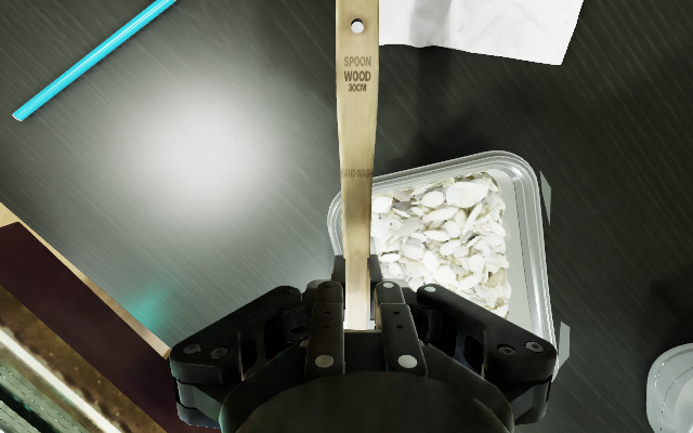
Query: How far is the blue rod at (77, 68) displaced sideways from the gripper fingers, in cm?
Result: Left by 20.7 cm
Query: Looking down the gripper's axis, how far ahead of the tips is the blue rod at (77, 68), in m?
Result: 0.097 m
